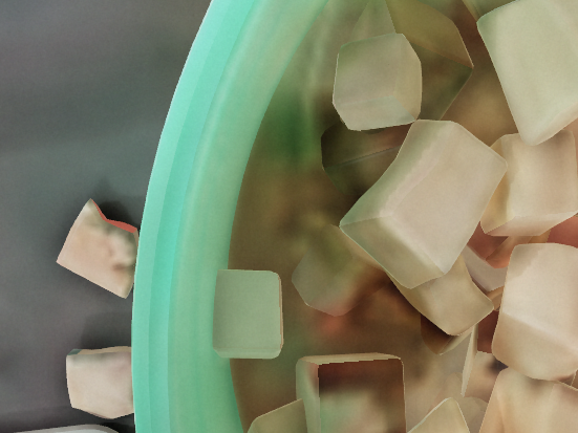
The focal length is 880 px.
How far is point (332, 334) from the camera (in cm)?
21.5
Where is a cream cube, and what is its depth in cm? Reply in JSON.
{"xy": [560, 69], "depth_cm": 16.2}
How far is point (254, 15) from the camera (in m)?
0.133
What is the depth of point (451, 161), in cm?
16.5
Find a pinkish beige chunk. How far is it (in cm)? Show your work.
Position in the image: (107, 261)
Edges: (89, 280), (120, 222)
Size in the image = sqrt((120 - 89)^2 + (280 - 222)^2) = 66 px
Physical size ≈ 2.0 cm
Depth = focal length * physical size / size in the image = 880 * 2.0 / 66 = 26.7 cm
